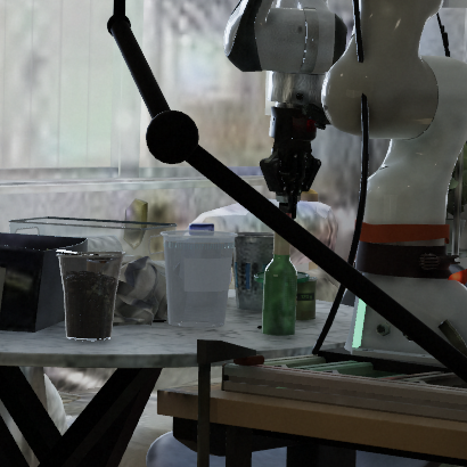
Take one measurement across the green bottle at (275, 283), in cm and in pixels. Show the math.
Physical size ≈ 4.9 cm
Edge pixels: (263, 283), (297, 285)
Apparent size = √((297 − 263)² + (285 − 283)²) = 34 px
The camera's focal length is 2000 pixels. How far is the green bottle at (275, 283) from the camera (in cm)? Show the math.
Distance = focal length × physical size ÷ apparent size = 2000 × 4.9 ÷ 34 = 288.2 cm
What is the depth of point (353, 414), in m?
2.32
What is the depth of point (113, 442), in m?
3.18
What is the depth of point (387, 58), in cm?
251.1
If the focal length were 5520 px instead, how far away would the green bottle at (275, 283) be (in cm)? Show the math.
Distance = focal length × physical size ÷ apparent size = 5520 × 4.9 ÷ 34 = 795.5 cm
